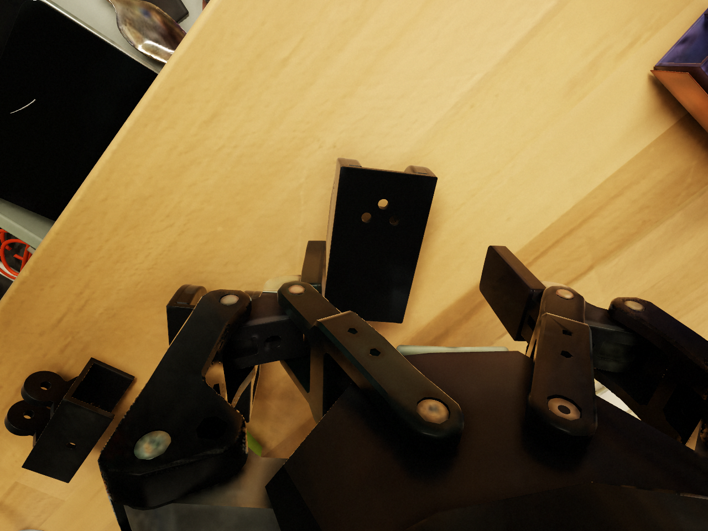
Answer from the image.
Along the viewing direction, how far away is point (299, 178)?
Somewhere near 221 millimeters.
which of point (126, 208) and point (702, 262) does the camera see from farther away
That would be point (702, 262).
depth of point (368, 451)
Around 72 millimeters.
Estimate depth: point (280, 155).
Roughly 214 millimeters from the viewpoint.
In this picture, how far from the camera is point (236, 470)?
It's roughly 72 millimeters from the lens.
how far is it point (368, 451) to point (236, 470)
Looks like 24 millimeters.
